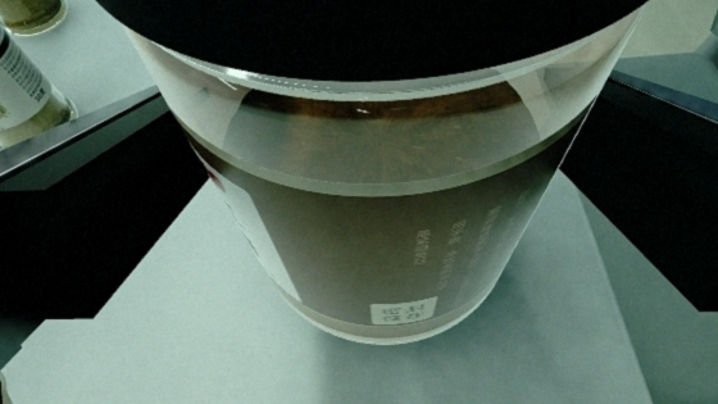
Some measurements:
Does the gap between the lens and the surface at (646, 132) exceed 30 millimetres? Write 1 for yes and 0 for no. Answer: 1
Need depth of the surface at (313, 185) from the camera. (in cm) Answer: 6.1 centimetres
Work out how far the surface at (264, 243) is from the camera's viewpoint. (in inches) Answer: 3.6 inches
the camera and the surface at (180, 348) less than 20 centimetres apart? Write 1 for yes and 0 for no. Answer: 1
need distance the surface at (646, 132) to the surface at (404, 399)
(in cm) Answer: 11.6 centimetres
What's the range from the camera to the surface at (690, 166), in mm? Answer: 60 millimetres
